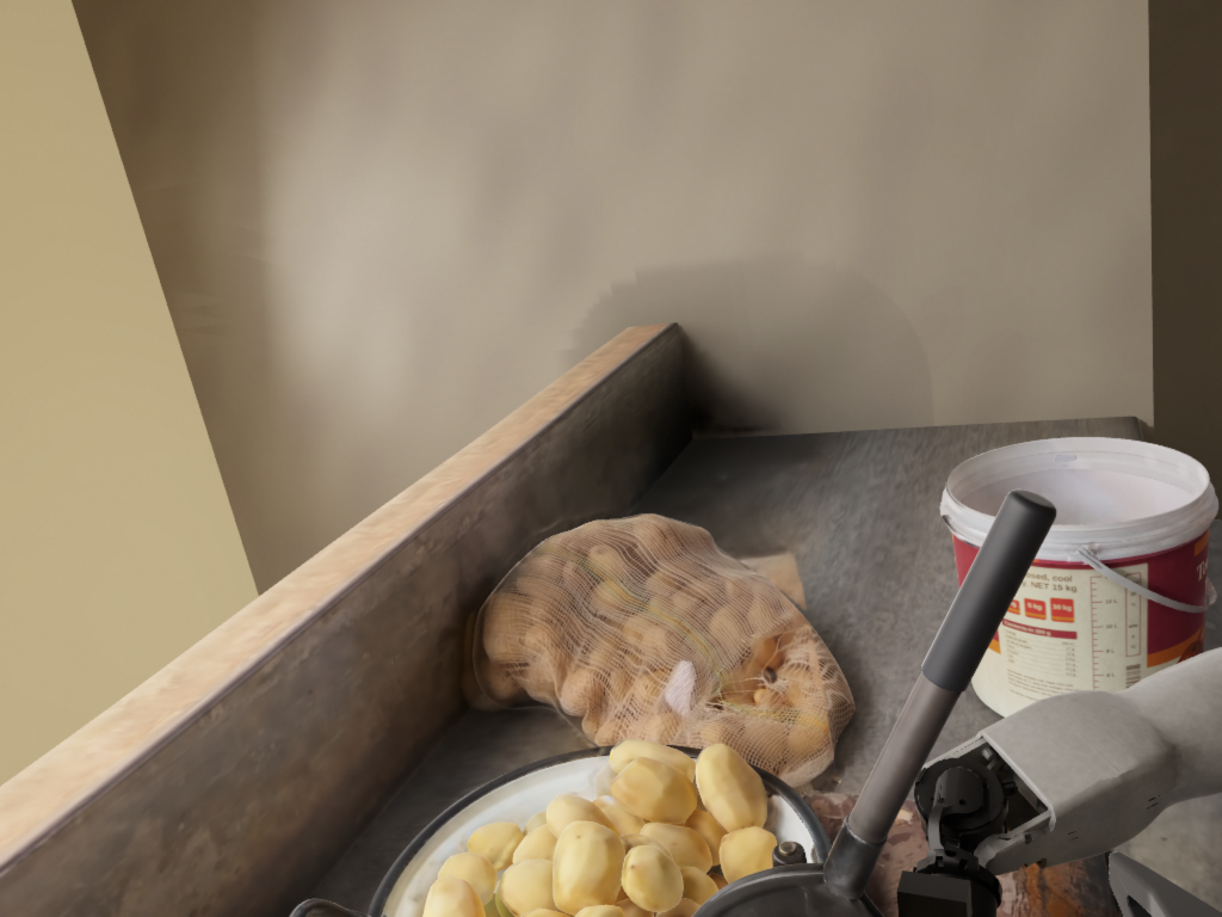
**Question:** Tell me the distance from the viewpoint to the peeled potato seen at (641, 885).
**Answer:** about 95.1 cm

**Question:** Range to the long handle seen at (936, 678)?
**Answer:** about 52.9 cm

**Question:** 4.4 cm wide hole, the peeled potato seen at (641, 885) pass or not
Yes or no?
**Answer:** no

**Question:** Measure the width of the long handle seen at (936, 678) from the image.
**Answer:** about 2.4 cm

